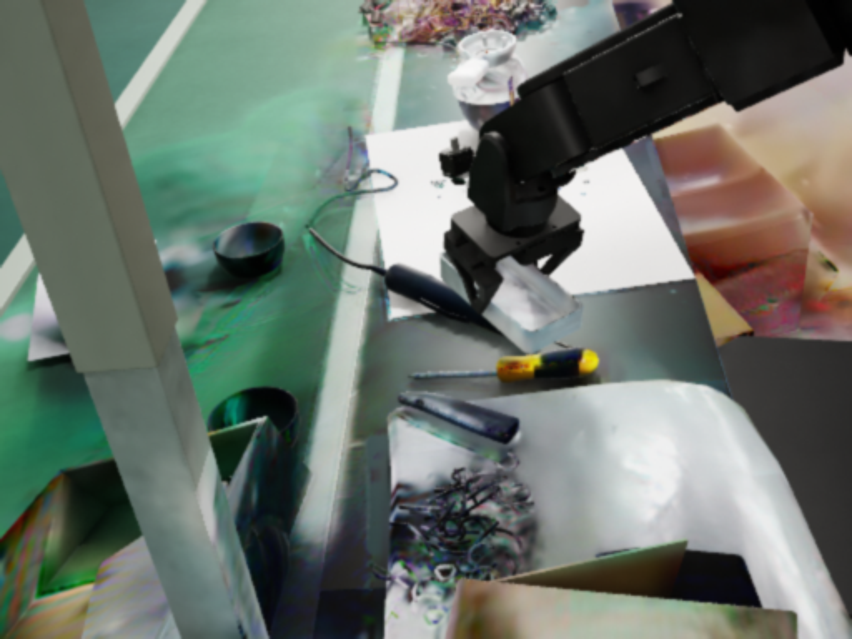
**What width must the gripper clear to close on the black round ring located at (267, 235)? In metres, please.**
Approximately 0.09 m.

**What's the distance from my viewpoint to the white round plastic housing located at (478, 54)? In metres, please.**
Approximately 1.50 m.

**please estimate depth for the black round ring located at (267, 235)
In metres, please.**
Approximately 1.36 m.

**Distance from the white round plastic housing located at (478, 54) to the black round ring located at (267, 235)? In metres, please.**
Approximately 0.41 m.

